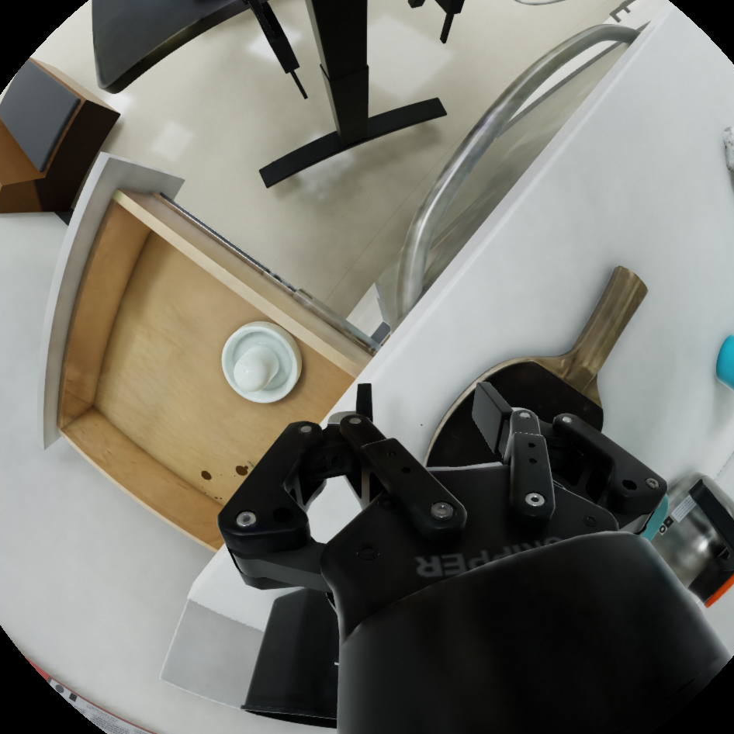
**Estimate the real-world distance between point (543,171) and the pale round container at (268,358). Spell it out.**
three hundred twenty-seven millimetres

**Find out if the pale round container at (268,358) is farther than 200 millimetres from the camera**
yes

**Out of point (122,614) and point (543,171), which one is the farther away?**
point (122,614)

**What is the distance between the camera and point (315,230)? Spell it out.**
nine hundred seventy-two millimetres

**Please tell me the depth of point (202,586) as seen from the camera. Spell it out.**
three hundred thirty-two millimetres

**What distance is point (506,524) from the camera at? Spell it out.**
seventy millimetres

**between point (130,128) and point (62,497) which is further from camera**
point (130,128)

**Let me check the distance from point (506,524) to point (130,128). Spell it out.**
one thousand five hundred ninety-two millimetres

